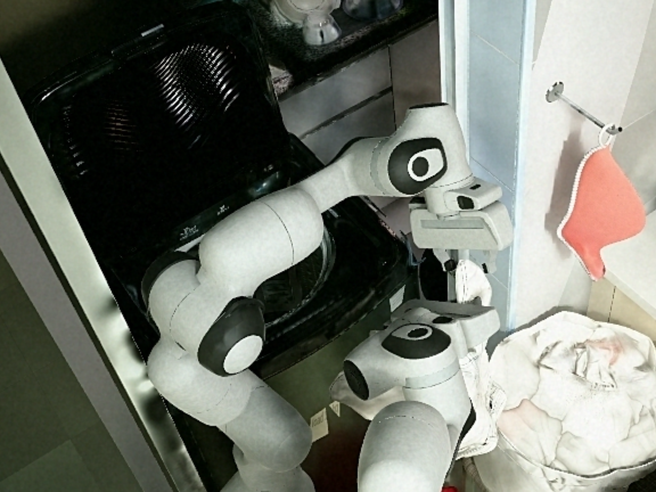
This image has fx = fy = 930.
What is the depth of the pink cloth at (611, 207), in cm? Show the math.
Actual span ≈ 14.3 cm
Opposite edges: (574, 182), (643, 228)
Apparent span = √((643 - 574)² + (228 - 182)²) = 83 px
Distance = focal length × actual span / apparent span = 930 × 14.3 / 83 = 160.2 cm
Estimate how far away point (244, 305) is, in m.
1.297
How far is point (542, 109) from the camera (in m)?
1.604
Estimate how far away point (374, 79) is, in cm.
284.9
